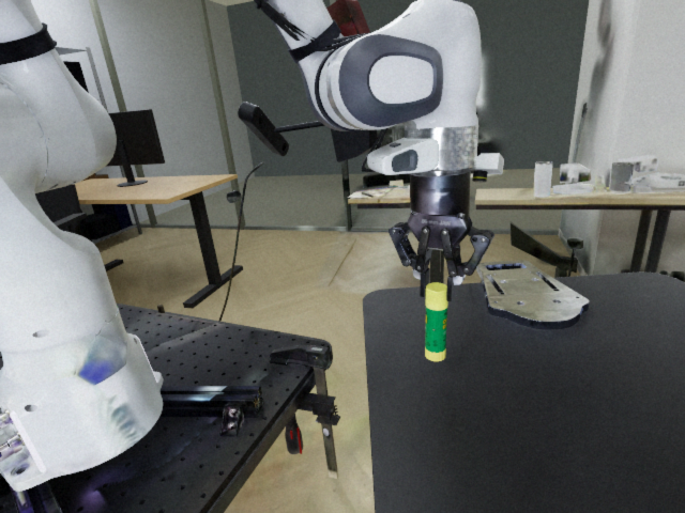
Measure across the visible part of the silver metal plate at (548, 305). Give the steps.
Real size ≈ 21.4 cm
Edges: (480, 278), (583, 312)
Apparent size = √((583 - 480)² + (312 - 278)²) = 108 px
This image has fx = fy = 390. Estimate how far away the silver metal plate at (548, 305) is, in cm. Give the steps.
Distance from the camera = focal length · real size / apparent size = 390 · 21.4 / 108 = 77.3 cm
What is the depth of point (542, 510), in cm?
41.6
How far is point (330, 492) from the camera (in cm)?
125.4
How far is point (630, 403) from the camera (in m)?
0.54
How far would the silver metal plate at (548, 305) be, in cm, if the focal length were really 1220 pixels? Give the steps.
Distance from the camera = focal length · real size / apparent size = 1220 · 21.4 / 108 = 241.7 cm
